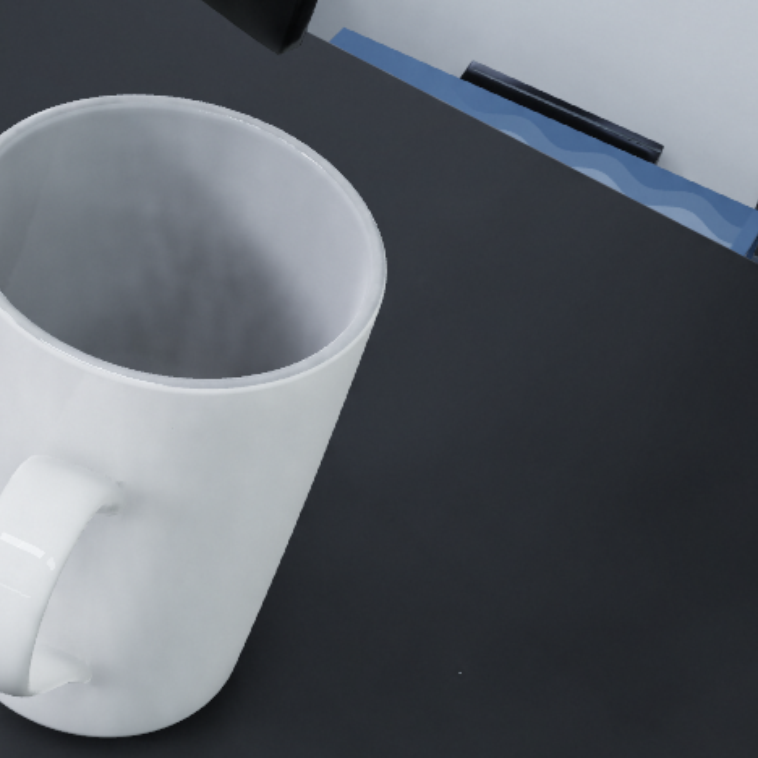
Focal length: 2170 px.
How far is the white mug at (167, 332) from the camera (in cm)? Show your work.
Actual span ~ 14.2 cm
Edge pixels: (156, 730), (174, 97)
Span in the image = sqrt((174 - 156)**2 + (730 - 97)**2) = 633 px
Distance = focal length * actual span / span in the image = 2170 * 14.2 / 633 = 48.7 cm
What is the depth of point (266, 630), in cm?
52.9
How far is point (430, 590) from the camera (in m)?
0.551
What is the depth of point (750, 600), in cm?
57.5
